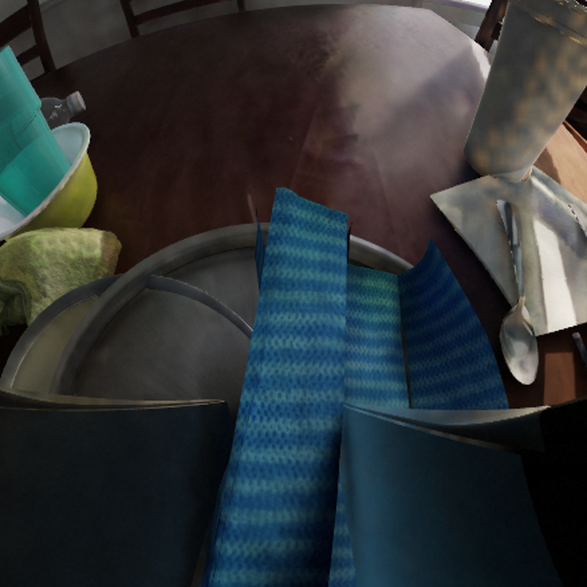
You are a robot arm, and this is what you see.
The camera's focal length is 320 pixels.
The camera sees the spoon near x=524, y=361 at a depth of 18.0 cm.
Of point x=279, y=148 and point x=373, y=69, the shallower in depth is point x=279, y=148.
The photo places the chair near x=40, y=40 at a depth of 49.1 cm.
The z-distance from the camera to point x=526, y=144 is 19.5 cm.
